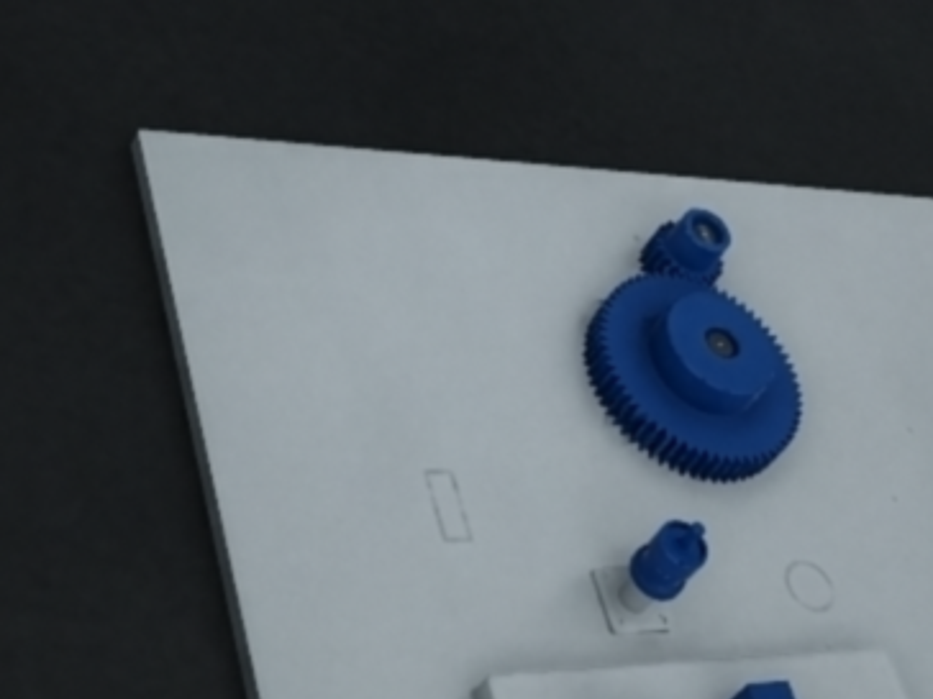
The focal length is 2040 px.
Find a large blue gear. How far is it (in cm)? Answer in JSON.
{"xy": [752, 416], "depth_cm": 54.7}
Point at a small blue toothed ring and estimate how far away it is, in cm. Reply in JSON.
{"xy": [693, 259], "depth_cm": 57.1}
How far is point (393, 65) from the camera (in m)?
0.600
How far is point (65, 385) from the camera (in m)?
0.470
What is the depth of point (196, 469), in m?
0.472
